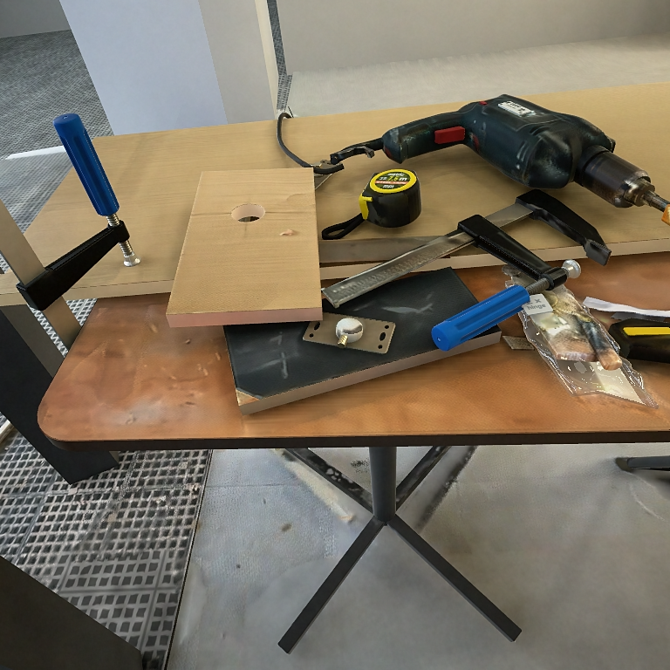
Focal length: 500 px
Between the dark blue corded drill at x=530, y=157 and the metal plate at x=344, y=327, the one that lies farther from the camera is the dark blue corded drill.
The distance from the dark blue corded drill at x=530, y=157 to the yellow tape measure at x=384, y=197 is 17.9 cm.
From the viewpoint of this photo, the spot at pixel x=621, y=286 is 50.6 cm away.
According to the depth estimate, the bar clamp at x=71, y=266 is 49.9 cm from the camera.
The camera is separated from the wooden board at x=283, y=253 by 51.7 cm.
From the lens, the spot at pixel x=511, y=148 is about 59.4 cm away.
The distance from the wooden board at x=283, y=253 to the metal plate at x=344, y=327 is 11.9 cm.
